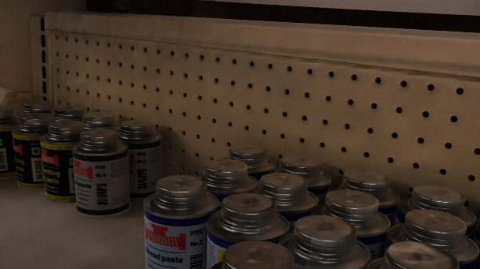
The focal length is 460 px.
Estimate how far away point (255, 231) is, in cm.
35.1
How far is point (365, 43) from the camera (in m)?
0.457
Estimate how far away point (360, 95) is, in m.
0.474
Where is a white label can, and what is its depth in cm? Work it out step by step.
Location: (107, 155)
Edge pixels: (99, 128), (102, 217)
Apparent size = √((102 − 99)² + (217 − 128)²) = 89 px
Physical size ≈ 10.9 cm
Distance = focal length × physical size / apparent size = 460 × 10.9 / 89 = 56.3 cm
